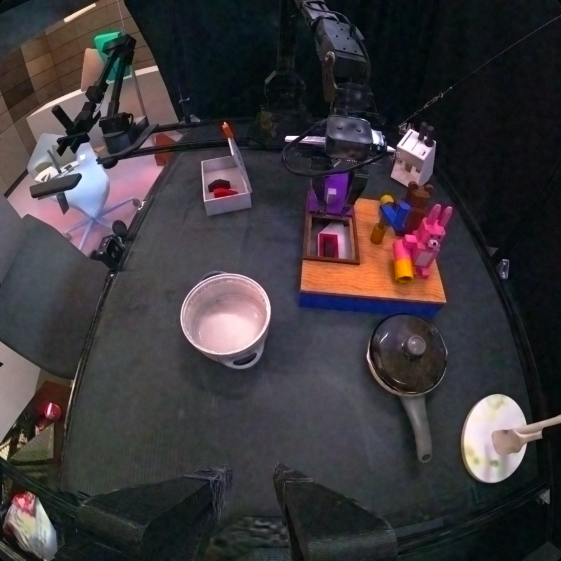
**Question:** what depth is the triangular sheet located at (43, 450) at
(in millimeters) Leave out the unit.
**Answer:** 408

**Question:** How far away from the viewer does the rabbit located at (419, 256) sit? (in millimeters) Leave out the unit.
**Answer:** 352

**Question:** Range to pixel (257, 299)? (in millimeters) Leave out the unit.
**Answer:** 383

